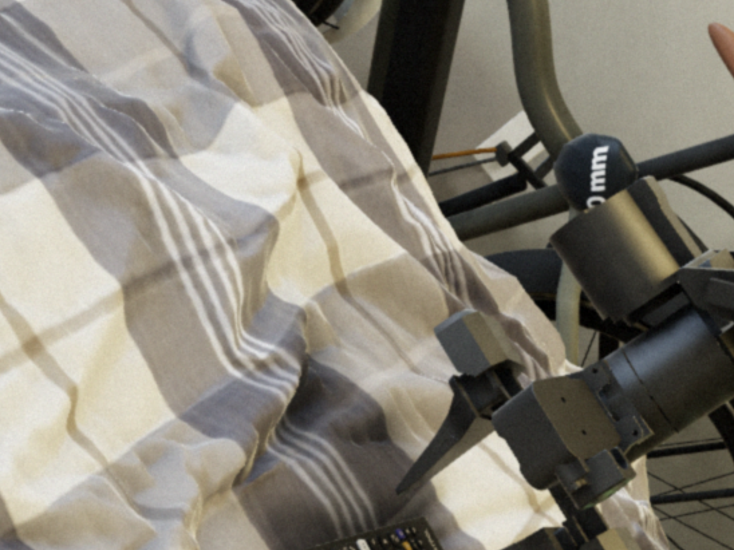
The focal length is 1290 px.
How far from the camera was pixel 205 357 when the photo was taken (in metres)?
0.77

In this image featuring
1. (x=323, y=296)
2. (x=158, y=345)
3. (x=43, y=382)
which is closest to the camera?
(x=43, y=382)

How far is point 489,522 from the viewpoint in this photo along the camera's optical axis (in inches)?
34.75

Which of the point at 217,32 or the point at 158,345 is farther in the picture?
the point at 217,32

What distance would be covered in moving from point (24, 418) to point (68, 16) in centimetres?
35.9

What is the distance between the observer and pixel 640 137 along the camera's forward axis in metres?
2.04

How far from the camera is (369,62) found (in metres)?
2.17

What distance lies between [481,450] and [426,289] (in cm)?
12.7

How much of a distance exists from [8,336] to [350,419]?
25.4 centimetres

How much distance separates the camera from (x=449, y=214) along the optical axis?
187.9cm

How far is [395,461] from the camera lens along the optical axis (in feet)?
2.78

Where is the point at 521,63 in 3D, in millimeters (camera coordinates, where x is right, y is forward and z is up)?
(196, 1627, 268)

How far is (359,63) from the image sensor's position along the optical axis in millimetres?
2174

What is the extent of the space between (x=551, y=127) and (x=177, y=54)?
80.5 cm

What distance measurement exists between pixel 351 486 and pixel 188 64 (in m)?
0.33

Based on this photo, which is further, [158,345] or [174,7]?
[174,7]

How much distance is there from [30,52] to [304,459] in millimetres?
309

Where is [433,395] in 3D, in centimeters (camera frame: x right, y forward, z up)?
(4.6, 90.0, -8.4)

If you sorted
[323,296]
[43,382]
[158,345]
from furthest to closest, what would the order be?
1. [323,296]
2. [158,345]
3. [43,382]

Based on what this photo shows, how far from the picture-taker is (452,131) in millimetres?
2151

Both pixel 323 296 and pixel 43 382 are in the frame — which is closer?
pixel 43 382

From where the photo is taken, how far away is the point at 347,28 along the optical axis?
2028 millimetres

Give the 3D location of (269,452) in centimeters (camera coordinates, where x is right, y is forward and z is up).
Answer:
(-5.8, 77.7, -10.6)
